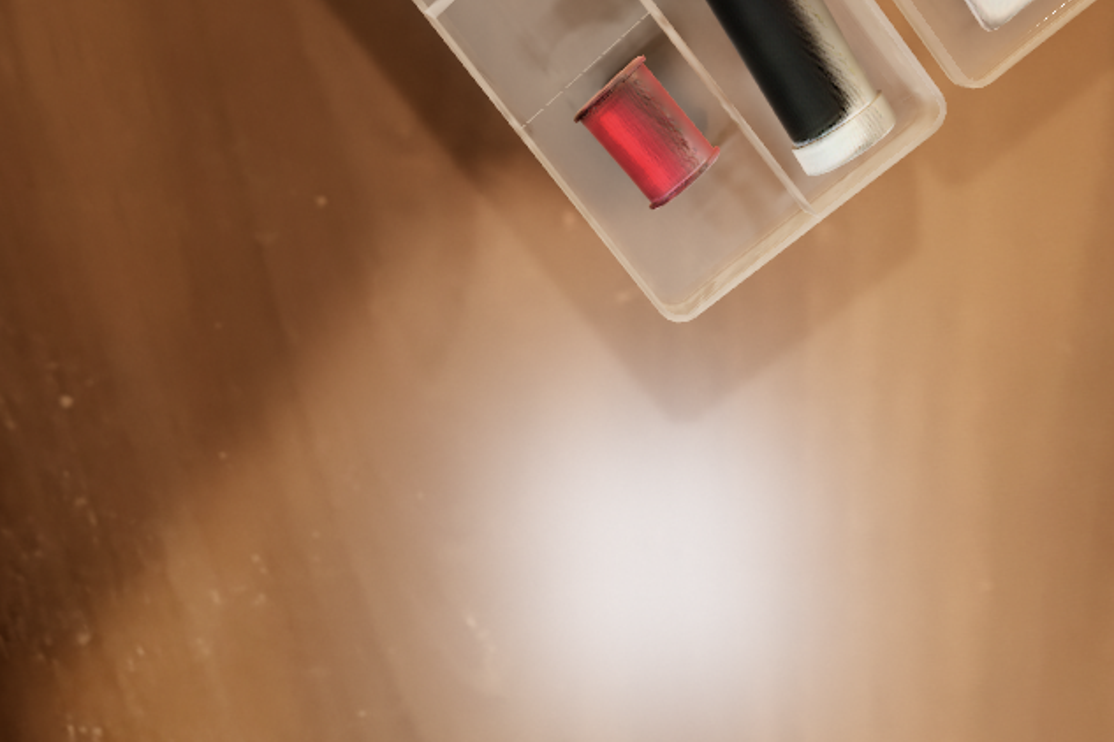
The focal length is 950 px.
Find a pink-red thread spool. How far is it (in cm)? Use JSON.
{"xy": [625, 122], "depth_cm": 17.5}
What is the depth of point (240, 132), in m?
0.187
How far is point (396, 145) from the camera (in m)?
0.190
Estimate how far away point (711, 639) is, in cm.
22.8
